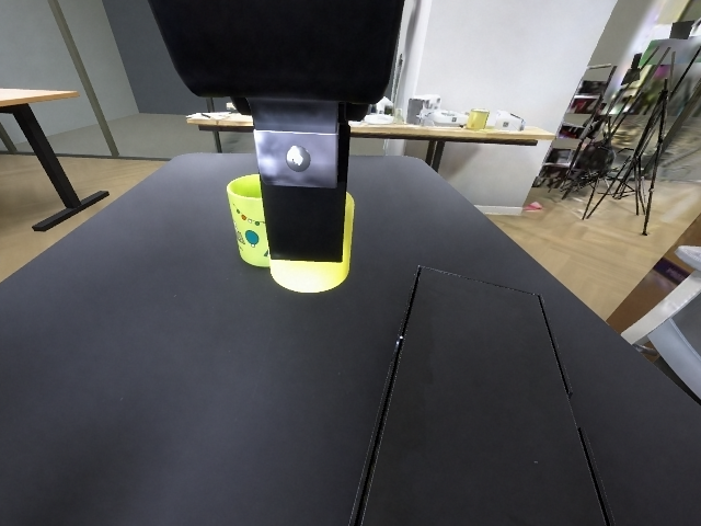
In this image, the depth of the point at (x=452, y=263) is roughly 16 inches.
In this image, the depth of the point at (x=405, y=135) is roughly 60 inches.
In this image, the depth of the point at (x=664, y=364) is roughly 27 inches.
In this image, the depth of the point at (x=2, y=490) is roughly 6 inches.
